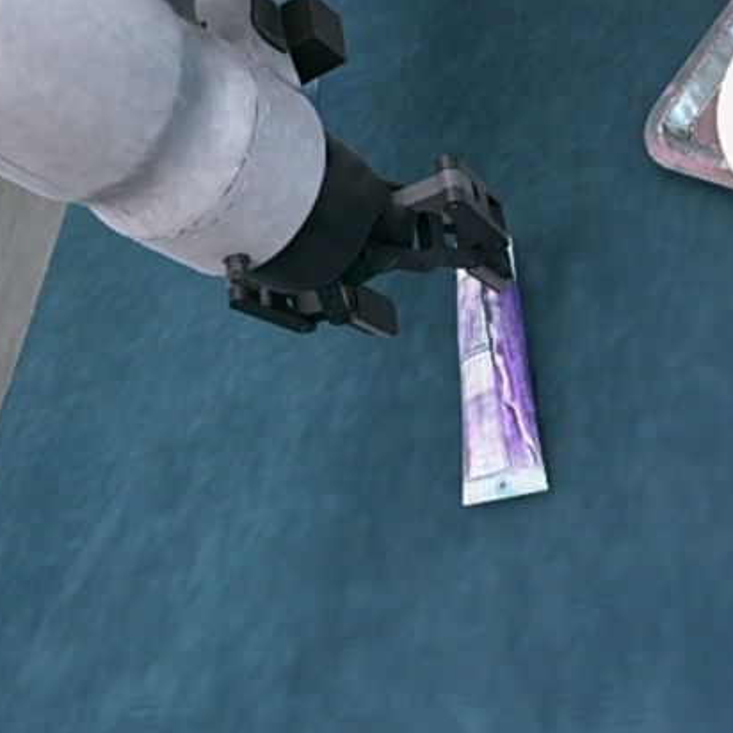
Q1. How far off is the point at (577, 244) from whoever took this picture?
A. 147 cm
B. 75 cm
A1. B.

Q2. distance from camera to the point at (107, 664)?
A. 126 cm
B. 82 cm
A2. B.

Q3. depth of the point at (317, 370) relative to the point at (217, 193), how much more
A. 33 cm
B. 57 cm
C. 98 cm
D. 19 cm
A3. A.

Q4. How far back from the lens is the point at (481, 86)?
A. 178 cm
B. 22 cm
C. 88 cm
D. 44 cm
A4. C.

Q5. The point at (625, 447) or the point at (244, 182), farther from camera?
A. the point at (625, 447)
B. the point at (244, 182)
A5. A.

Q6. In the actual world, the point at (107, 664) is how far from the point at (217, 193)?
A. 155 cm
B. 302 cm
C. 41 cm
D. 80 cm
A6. C.

